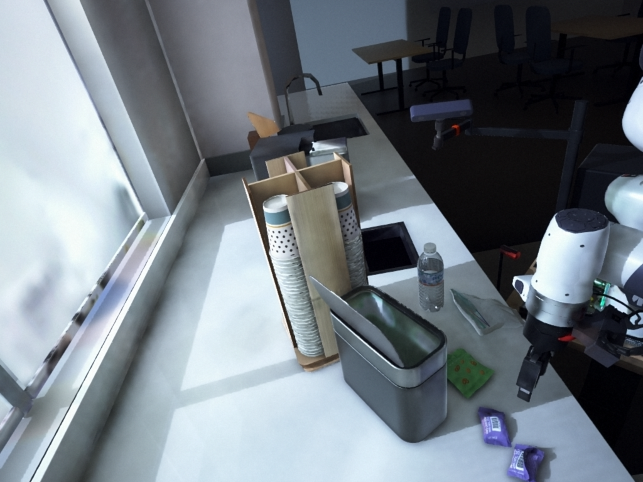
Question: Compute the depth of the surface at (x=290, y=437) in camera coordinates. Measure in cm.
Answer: 82.7 cm

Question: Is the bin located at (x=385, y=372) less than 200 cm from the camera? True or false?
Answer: true

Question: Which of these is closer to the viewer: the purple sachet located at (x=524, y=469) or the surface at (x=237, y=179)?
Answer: the purple sachet located at (x=524, y=469)

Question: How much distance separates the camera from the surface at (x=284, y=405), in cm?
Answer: 89.5 cm

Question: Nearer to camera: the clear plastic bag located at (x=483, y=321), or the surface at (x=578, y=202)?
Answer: the clear plastic bag located at (x=483, y=321)

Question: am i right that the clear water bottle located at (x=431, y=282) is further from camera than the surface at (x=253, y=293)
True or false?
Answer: false

